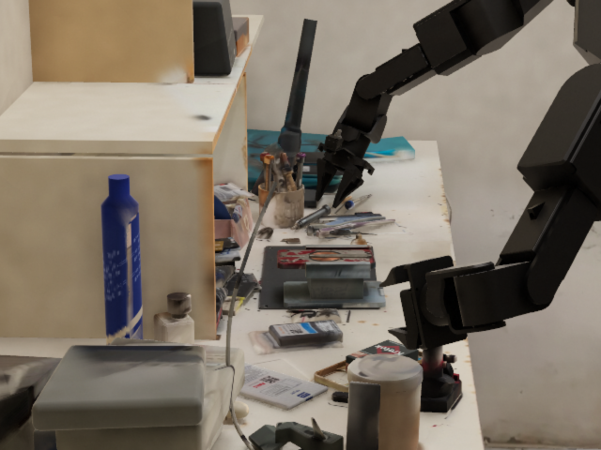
### How distant is the grey-lidded box at <92, 372> from the phone case at <327, 370> (meters)?
0.48 meters

### Which lies at the greater depth: the grey-lidded box at <92, 372> or the surface at <223, 294>?
the surface at <223, 294>

### Please tell me the depth of the grey stand at <346, 279> as seen from the camera. Answer in meters.
2.50 meters

### What's the depth of the surface at <324, 214> in this frame (meters)?
2.97 meters

